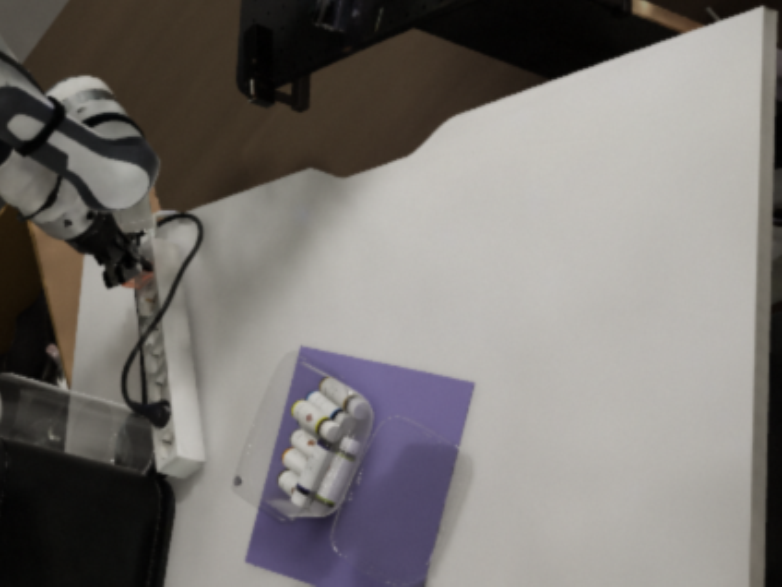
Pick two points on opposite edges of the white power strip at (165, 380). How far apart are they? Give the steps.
Physical size ≈ 6.2 cm
Opposite edges: (145, 383), (195, 376)
Size in pixels = √((195 − 145)² + (383 − 376)²) = 50 px
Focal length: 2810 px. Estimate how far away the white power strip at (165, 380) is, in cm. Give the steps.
Distance = focal length × physical size / size in pixels = 2810 × 6.2 / 50 = 348.4 cm
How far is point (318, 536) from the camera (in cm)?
317.5
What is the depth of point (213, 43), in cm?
502.6
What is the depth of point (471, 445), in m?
3.000
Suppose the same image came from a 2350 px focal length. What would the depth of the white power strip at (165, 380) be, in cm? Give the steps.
Distance = focal length × physical size / size in pixels = 2350 × 6.2 / 50 = 291.4 cm
